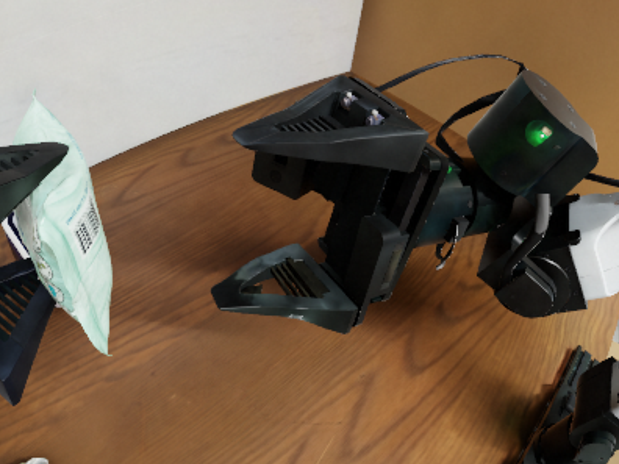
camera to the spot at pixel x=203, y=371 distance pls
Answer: around 0.457 m
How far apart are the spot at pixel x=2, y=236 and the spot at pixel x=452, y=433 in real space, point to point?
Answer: around 0.650 m
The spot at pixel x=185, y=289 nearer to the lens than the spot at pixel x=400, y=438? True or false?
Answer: false
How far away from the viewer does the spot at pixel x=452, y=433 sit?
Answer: around 0.453 m
